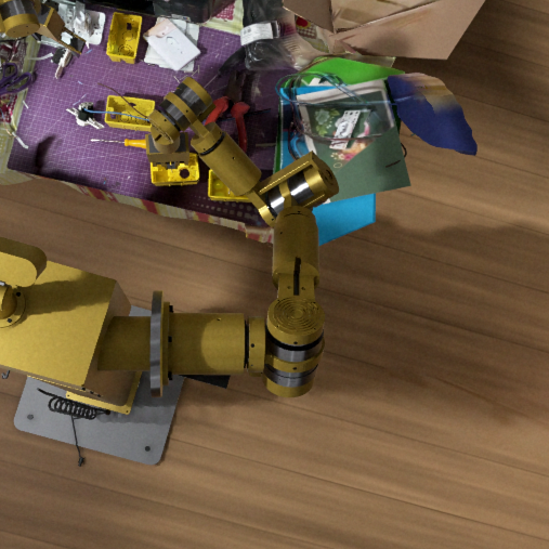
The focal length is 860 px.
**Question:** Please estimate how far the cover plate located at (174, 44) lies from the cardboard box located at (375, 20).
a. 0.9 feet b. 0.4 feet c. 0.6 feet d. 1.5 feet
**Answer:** d.

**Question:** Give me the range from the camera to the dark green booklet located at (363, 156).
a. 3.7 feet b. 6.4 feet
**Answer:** b.

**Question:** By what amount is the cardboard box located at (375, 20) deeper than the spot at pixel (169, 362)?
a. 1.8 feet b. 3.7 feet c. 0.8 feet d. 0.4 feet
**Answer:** a.

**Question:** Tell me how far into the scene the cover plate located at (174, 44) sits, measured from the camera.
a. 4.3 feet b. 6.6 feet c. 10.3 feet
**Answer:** b.

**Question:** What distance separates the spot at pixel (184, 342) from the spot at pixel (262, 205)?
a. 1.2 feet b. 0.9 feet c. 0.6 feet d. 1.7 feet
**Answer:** a.

